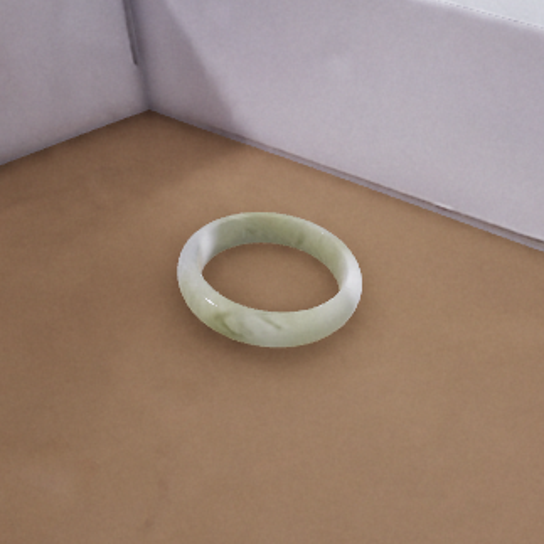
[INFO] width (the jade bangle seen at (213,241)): 7.5 centimeters
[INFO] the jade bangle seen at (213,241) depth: 17.1 centimeters
